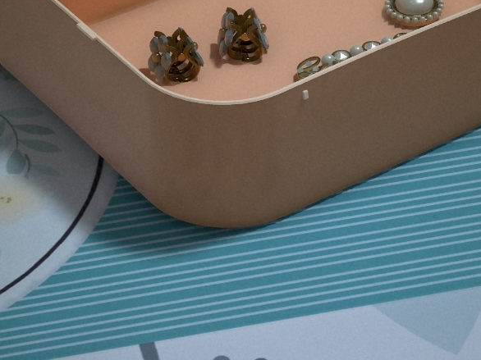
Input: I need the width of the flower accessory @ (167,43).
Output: around 1.8 cm
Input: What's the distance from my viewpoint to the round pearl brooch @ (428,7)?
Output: around 87.1 cm
